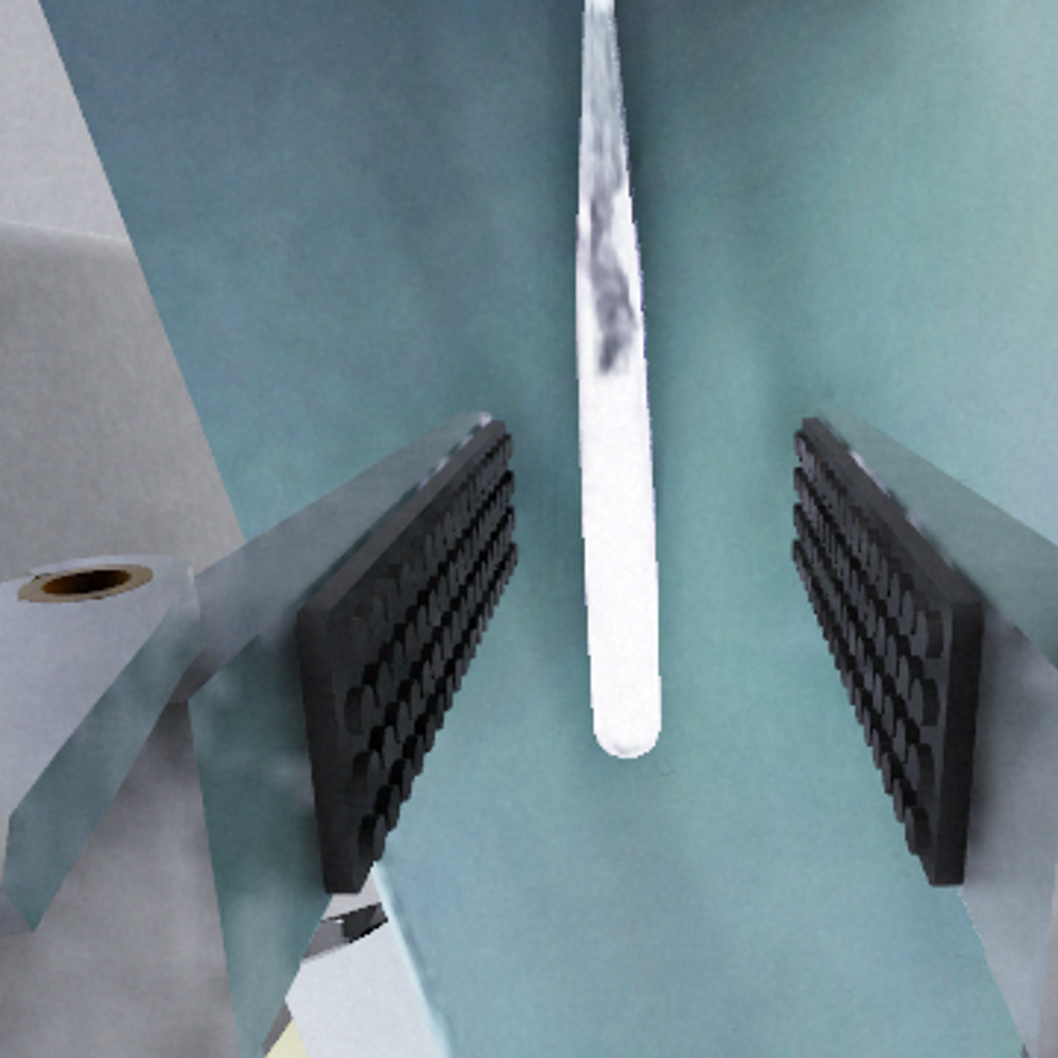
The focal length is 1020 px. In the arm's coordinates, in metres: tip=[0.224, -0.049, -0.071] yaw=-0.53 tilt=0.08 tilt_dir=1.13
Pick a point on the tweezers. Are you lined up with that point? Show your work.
Tweezers: at (603, 283)
Where the gripper would land: (657, 470)
Gap right in the picture: about -0.007 m
Gap up in the picture: about 0.028 m
Picture right, in the arm's axes = (cos(yaw), sin(yaw)) = (cos(-0.53), sin(-0.53)) = (0.863, -0.506)
Picture up, in the arm's axes = (-sin(yaw), cos(yaw)) = (0.506, 0.863)
Move = gap right * picture right + gap up * picture up = -0.007 * (0.863, -0.506) + 0.028 * (0.506, 0.863) = (0.008, 0.028) m
Goal = tip + move = (0.224, -0.049) + (0.008, 0.028) = (0.232, -0.021) m
Length of the move = sqrt(0.008^2 + 0.028^2) = 0.029 m
Lined up (within 0.02 m)? 0.029 >= 0.02, so no
